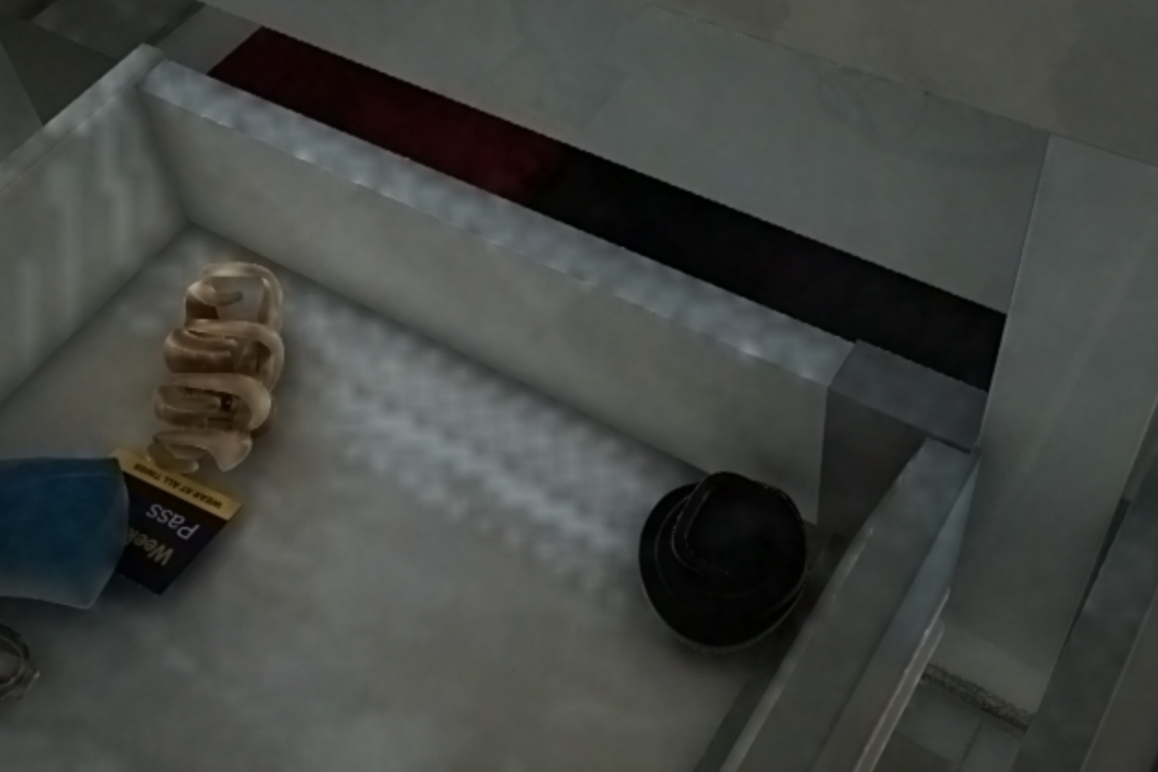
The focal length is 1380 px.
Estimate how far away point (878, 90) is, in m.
0.28
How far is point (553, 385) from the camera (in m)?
0.43
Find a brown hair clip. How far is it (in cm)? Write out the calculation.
Location: (218, 418)
Endpoints: (165, 361), (278, 378)
Size in the image = sqrt((278 - 165)**2 + (378 - 361)**2) = 114 px
Actual size ~ 3.8 cm
Distance = focal length * actual size / size in the image = 1380 * 3.8 / 114 = 46.0 cm
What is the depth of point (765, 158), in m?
0.32
